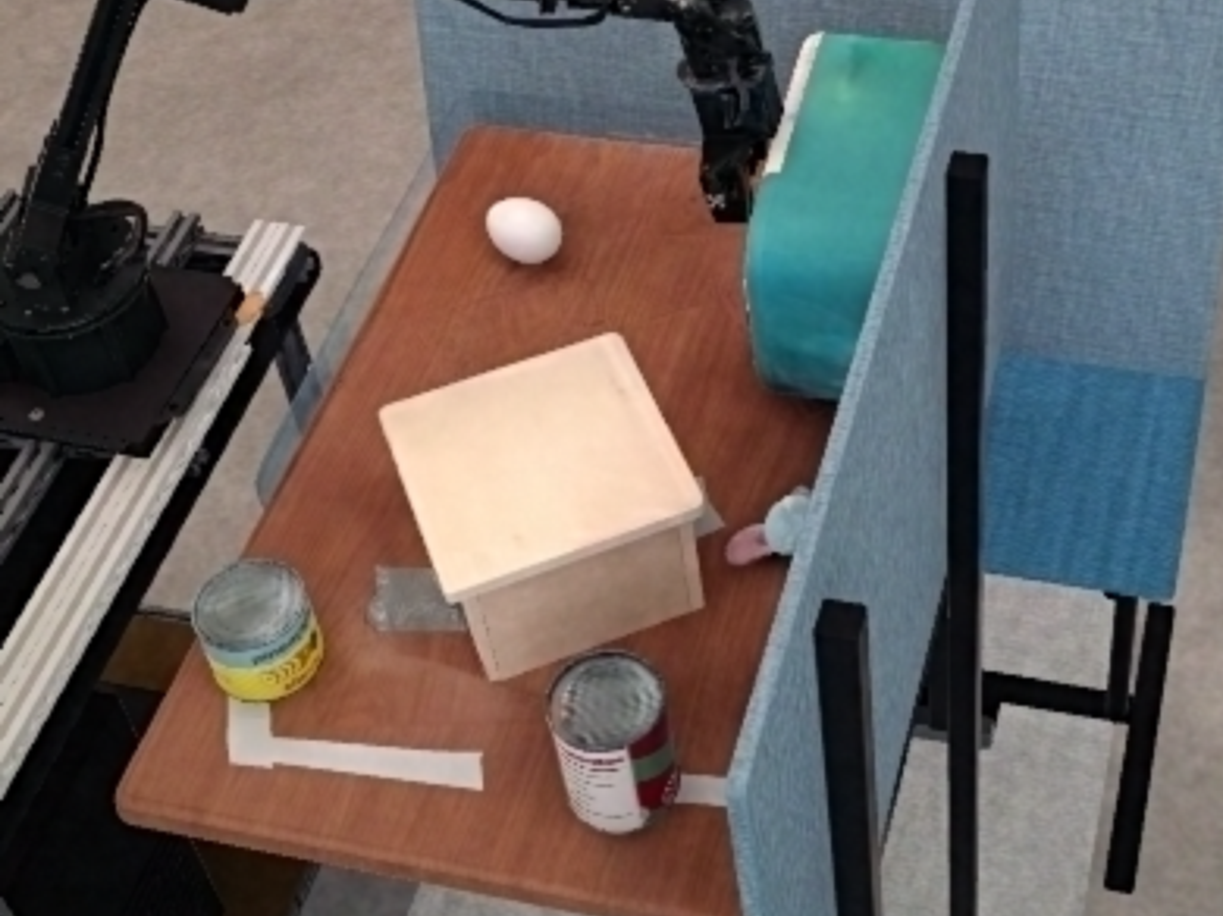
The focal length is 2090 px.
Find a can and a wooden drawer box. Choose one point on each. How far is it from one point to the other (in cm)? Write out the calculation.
Can: pixel (258, 635), depth: about 116.7 cm
Wooden drawer box: pixel (497, 478), depth: about 117.1 cm
Gap in the image plane: about 15.8 cm
Depth gap = 117.1 - 116.7 = 0.4 cm
Total distance = sqrt(gap in the image plane^2 + depth gap^2) = sqrt(15.8^2 + 0.4^2) = 15.8 cm
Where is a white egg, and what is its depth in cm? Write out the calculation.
Location: (531, 239)
Edge pixels: (489, 230), (561, 230)
Span in pixels = 561 - 489 = 72 px
Real span: about 4.9 cm
Depth = focal length * real span / span in pixels = 2090 * 4.9 / 72 = 142.2 cm
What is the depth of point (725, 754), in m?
1.157
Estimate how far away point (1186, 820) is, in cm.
185.7
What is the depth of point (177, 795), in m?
1.157
